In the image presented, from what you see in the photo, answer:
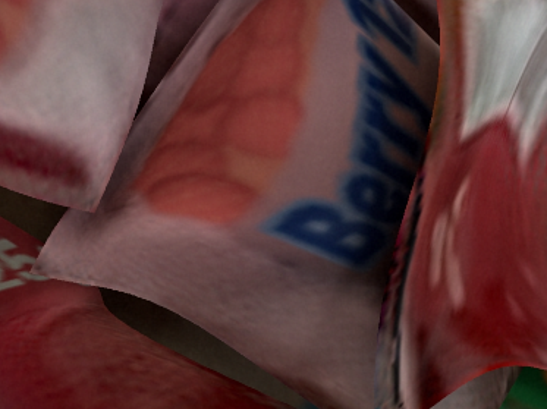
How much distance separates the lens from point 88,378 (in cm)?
15.1

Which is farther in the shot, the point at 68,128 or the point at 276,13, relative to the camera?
the point at 276,13

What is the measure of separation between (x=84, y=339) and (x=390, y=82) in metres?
0.075

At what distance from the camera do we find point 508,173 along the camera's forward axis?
0.161m

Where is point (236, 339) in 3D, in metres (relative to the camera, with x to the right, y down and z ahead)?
(-0.007, 0.025, 0.168)

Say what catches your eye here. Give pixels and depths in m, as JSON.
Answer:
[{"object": "red packet", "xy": [512, 179], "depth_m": 0.161}]

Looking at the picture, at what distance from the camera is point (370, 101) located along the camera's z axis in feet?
0.564

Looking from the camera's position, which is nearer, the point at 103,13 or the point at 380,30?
the point at 103,13

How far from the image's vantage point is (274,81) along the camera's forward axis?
0.561ft

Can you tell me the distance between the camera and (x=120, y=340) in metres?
0.160

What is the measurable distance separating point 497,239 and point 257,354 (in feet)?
0.160

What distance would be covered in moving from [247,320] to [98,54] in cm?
5.5

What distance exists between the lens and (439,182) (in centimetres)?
15.8

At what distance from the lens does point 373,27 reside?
0.593 ft

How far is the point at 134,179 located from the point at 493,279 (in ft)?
0.219

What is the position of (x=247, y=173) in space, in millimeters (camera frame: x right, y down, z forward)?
(-5, -6, 164)

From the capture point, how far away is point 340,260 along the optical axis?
0.163 meters
